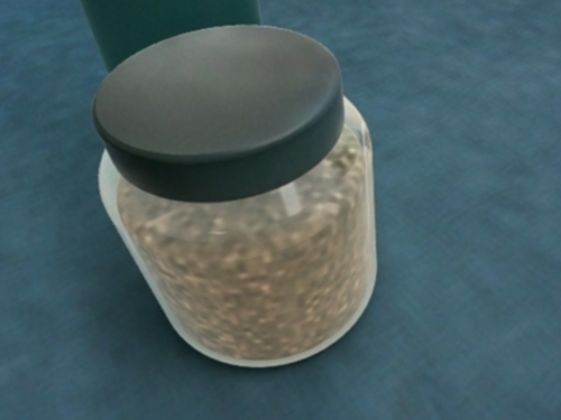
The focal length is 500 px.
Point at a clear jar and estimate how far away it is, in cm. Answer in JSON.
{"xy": [251, 286], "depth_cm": 12.7}
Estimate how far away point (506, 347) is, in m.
0.16
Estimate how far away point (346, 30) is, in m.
0.34
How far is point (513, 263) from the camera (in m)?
0.18
